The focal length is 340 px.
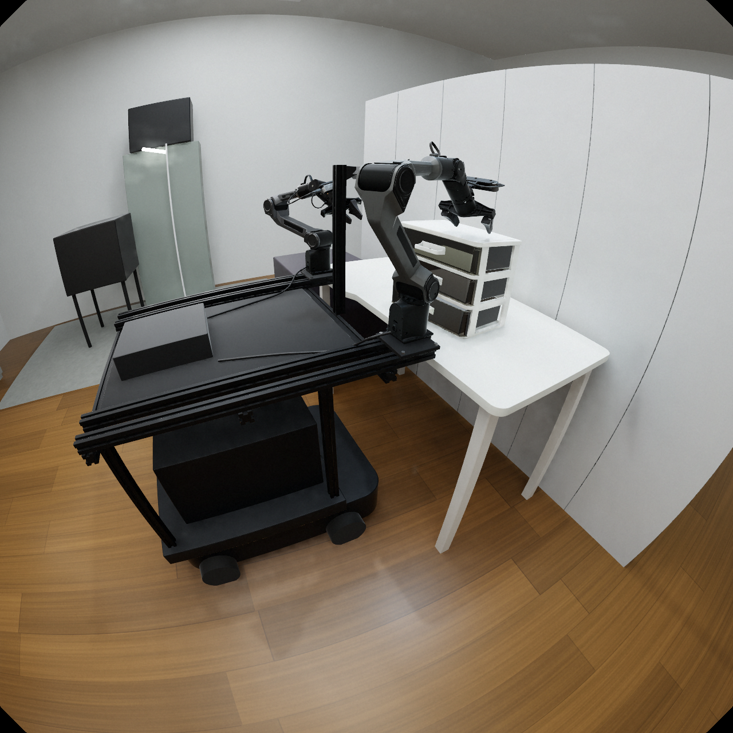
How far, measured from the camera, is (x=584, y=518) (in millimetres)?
1153

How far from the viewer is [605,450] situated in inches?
40.76

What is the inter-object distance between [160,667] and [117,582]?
393mm

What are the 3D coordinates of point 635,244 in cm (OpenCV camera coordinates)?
(81.7, -37.0, 77.8)

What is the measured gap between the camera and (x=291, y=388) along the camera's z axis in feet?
2.257

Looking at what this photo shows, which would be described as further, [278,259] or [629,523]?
[278,259]

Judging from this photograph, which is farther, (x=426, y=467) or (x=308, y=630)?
(x=426, y=467)

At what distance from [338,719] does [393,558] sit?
626 mm

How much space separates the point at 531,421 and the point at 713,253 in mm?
1000

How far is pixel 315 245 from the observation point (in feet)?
3.966

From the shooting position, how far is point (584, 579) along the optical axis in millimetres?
962

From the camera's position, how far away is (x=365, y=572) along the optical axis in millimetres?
1072

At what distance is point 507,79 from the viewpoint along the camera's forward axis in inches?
36.58

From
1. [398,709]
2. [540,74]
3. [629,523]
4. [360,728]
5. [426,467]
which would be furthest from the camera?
[426,467]

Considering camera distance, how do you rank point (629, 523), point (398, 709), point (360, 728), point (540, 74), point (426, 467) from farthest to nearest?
point (426, 467)
point (629, 523)
point (540, 74)
point (398, 709)
point (360, 728)

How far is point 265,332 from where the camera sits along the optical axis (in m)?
0.936

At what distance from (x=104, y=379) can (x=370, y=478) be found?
94.5cm

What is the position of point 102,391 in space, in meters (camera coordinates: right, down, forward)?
(-0.675, 0.065, 0.698)

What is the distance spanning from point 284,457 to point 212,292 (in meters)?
0.650

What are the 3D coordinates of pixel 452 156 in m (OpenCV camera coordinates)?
(0.395, -0.968, 1.354)

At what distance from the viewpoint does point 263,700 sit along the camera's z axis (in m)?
0.650

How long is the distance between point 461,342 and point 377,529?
78.5 cm

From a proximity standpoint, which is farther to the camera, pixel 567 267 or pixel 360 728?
pixel 567 267
